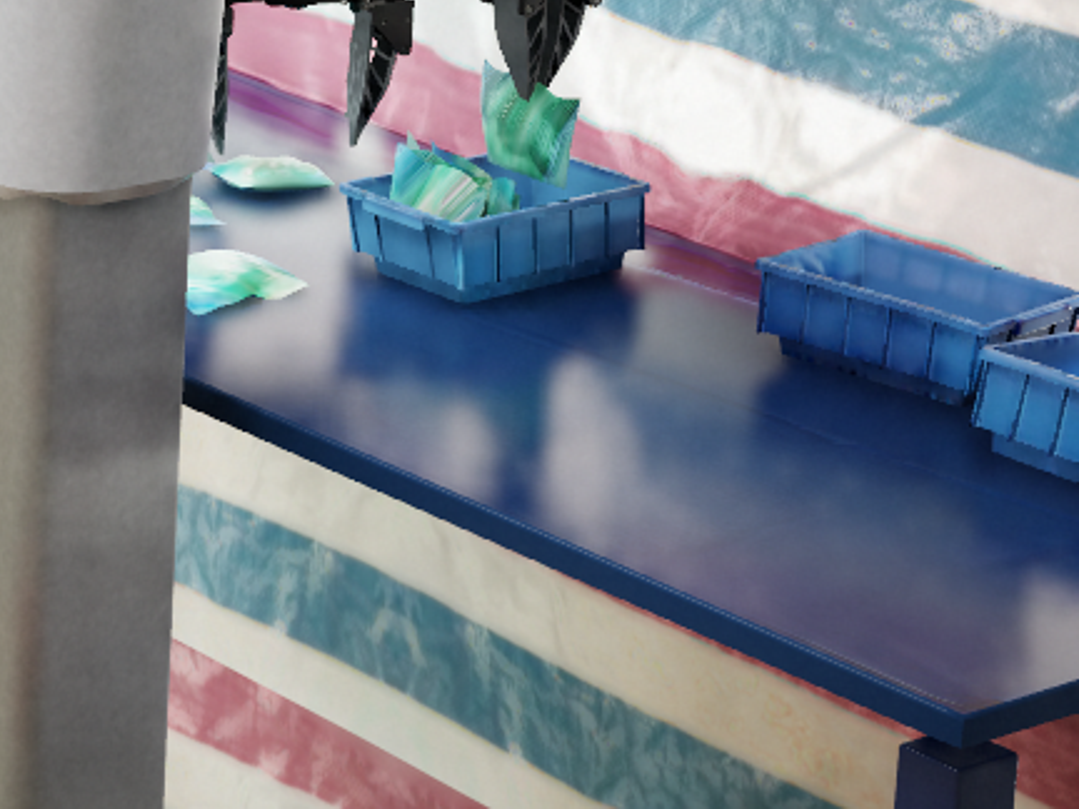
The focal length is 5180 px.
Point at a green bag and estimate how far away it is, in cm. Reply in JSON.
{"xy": [268, 176], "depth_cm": 294.6}
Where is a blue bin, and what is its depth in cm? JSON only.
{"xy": [847, 308], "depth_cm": 266.9}
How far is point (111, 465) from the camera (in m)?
2.523
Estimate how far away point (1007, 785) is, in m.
2.356
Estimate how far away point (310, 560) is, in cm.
322.7
